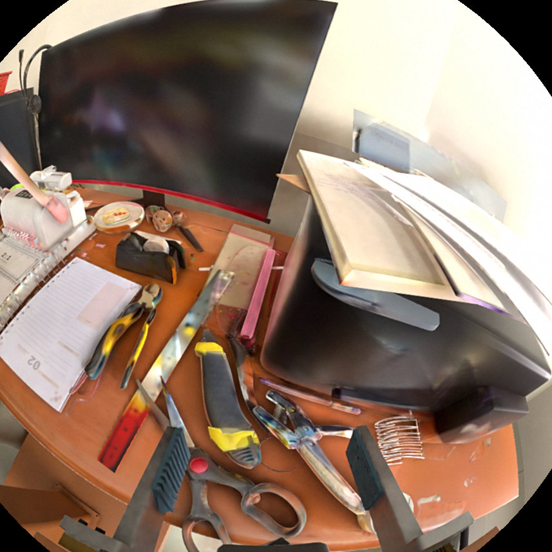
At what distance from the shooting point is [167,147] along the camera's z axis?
1.058 feet

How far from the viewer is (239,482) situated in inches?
6.25

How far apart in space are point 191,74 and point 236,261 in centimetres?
32.2

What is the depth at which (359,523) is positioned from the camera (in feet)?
0.463

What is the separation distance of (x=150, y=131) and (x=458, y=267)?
440mm

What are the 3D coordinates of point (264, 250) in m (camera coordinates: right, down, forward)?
(-0.022, -0.047, 0.444)

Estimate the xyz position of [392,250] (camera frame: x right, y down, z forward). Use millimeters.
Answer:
(62, -14, 116)

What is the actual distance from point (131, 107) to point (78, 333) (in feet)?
1.228

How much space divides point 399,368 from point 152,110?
1.604ft

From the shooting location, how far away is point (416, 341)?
0.548 ft

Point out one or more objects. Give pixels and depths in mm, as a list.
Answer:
- flat rectangular slab (259, 254): 433 mm
- black curved monitor (210, 89): 258 mm
- white ring bound planner (37, 346): 180 mm
- scissors (197, 469): 158 mm
- long ruler (174, 351): 257 mm

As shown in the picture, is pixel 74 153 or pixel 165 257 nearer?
pixel 165 257

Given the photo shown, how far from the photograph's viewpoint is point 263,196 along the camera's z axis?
13.20 inches

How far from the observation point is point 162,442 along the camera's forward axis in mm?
85

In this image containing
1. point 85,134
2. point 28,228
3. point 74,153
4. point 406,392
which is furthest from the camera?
point 74,153

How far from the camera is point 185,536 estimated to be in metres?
0.104

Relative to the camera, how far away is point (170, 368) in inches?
9.45

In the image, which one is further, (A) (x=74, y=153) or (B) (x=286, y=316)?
(A) (x=74, y=153)
